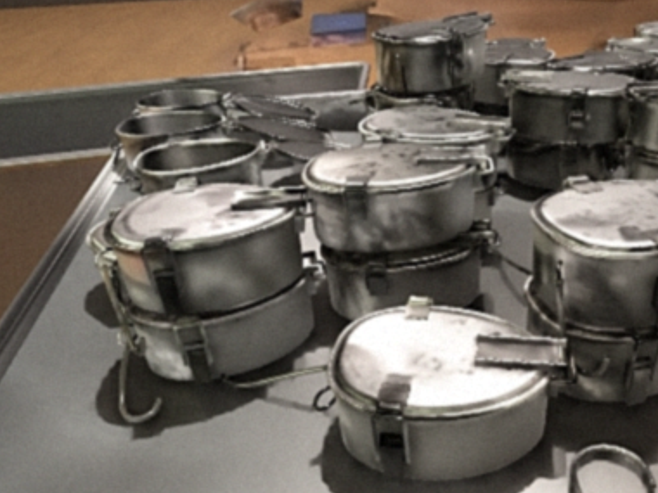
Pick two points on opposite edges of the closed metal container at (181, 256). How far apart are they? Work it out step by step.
Actual size ≈ 18.1 cm
Endpoints: (108, 292), (307, 196)
Apparent size = sqrt((307 - 108)^2 + (292 - 196)^2) = 221 px
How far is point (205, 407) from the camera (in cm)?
48.7
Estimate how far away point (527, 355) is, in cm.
41.1
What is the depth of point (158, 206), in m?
0.497
